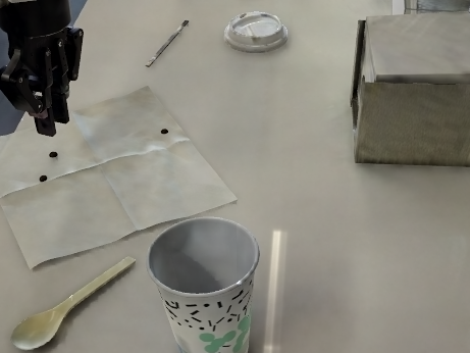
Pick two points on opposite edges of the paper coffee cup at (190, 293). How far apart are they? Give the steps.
Physical size: about 7.7 cm
Endpoints: (158, 289), (251, 301)
Apparent size = sqrt((251 - 158)^2 + (301 - 289)^2) = 94 px
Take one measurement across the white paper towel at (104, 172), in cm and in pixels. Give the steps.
Physical size: about 23.1 cm
Endpoints: (2, 207), (191, 143)
Apparent size = sqrt((191 - 2)^2 + (207 - 143)^2) = 200 px
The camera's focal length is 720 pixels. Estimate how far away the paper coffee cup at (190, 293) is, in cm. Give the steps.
Depth = focal length * physical size / apparent size = 720 * 7.7 / 94 = 59.0 cm
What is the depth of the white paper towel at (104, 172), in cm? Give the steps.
Depth = focal length * physical size / apparent size = 720 * 23.1 / 200 = 83.2 cm
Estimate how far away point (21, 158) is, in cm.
85.6
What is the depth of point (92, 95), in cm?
95.9
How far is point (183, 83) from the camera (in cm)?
97.9
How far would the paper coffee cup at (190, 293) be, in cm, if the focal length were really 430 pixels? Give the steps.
Depth = focal length * physical size / apparent size = 430 * 7.7 / 94 = 35.2 cm
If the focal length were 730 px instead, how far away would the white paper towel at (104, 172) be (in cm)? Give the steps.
Depth = focal length * physical size / apparent size = 730 * 23.1 / 200 = 84.3 cm
